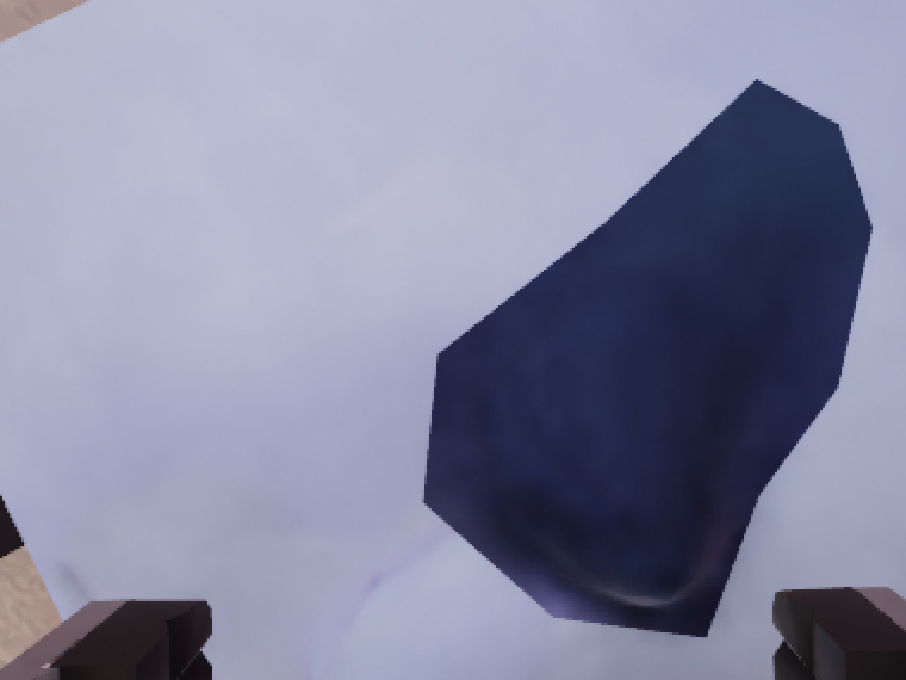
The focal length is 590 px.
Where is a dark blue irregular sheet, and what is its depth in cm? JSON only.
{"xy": [742, 318], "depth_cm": 22.1}
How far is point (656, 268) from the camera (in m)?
0.22
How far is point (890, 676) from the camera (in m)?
0.07
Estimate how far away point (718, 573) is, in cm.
22.0
